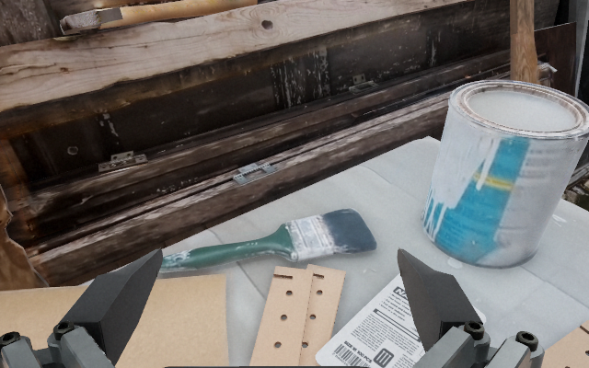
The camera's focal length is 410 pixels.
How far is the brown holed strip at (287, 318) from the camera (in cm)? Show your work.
True span ≈ 3.4 cm
Edges: (262, 314), (305, 321)
Span in the image = √((305 - 262)² + (321 - 314)²) = 44 px
Distance from the camera = focal length · true span / span in the image = 410 · 3.4 / 44 = 31.7 cm
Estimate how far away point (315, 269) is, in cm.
35.8
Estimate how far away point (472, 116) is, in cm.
31.4
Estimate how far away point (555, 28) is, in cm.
128.7
